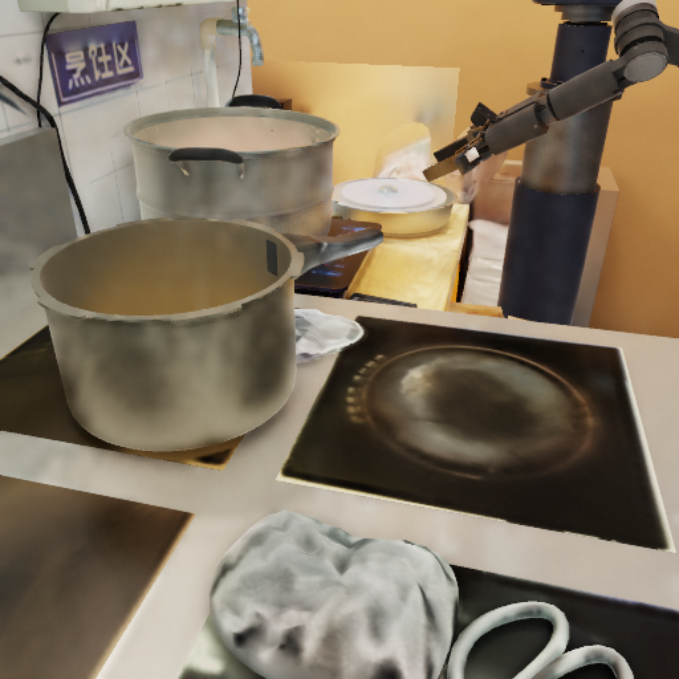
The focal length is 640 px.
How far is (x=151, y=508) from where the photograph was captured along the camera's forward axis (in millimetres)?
500

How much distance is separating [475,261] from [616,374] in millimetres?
1454

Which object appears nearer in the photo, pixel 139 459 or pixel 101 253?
pixel 139 459

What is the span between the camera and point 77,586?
436mm

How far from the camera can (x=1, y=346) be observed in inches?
28.14

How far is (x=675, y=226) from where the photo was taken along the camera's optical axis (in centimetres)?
220.3

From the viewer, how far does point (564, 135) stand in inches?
50.35

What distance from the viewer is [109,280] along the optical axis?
665 mm

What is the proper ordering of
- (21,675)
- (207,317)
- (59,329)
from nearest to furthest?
(21,675) < (207,317) < (59,329)

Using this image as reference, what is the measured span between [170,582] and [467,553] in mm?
210

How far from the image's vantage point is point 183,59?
3.787 feet

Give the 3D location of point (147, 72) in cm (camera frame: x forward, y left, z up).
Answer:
(104.6, 31.2, 43.5)

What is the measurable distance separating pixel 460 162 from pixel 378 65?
1.388m

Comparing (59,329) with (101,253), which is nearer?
(59,329)

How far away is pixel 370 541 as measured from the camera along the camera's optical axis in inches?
17.36

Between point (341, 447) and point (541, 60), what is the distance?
75.23 inches

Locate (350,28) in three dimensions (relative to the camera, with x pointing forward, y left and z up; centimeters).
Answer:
(216.6, -3.8, 104.7)
